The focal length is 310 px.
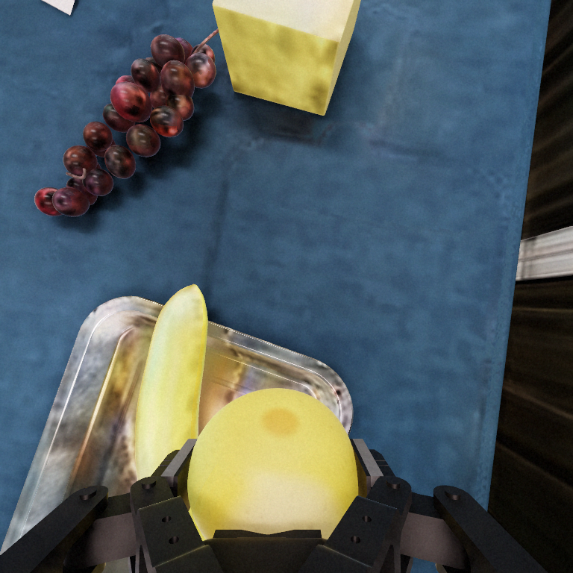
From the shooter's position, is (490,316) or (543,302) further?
(543,302)

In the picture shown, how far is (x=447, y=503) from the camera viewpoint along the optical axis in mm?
100

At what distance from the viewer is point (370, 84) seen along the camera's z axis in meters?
0.229

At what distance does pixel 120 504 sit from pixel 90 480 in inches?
5.56

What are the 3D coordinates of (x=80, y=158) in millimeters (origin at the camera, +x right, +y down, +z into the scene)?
(-130, -81, 197)

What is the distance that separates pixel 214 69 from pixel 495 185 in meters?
0.212

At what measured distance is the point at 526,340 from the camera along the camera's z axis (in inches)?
17.82

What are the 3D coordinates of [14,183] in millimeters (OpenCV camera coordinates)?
(-198, -75, 226)

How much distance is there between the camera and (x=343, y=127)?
227 millimetres

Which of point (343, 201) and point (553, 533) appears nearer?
point (343, 201)

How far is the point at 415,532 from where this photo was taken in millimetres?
102

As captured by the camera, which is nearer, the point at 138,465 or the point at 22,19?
the point at 138,465

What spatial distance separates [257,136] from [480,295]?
197mm

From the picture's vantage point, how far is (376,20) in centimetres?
23.1

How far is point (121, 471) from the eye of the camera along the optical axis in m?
0.211

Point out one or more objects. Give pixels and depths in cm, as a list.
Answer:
- yellow banana [160,384]: 17.8 cm

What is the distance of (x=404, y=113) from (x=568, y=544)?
561mm

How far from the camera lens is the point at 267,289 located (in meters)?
0.221
